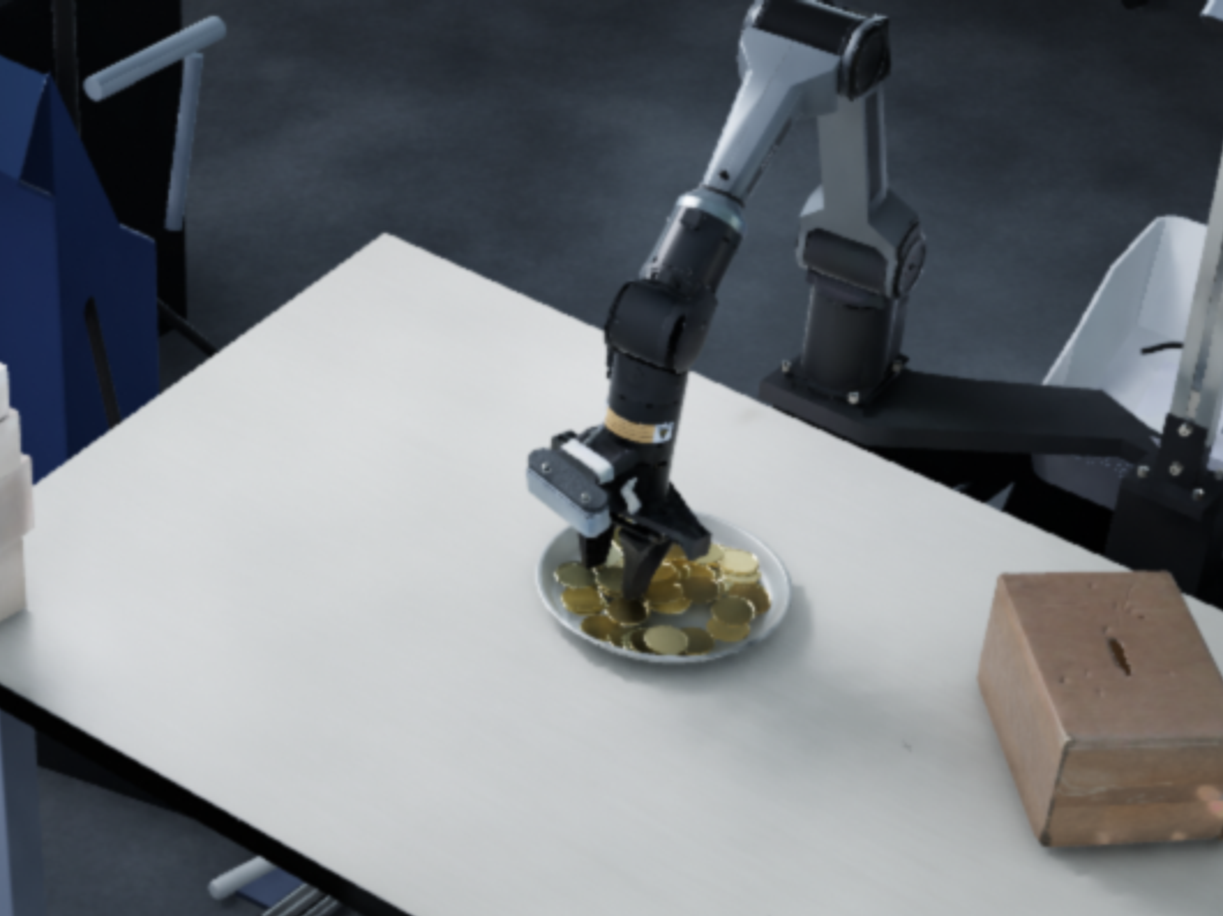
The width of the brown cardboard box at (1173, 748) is 0.17 m.
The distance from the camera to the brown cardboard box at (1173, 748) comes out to 2.00 m.
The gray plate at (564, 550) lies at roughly 2.30 m from the camera.
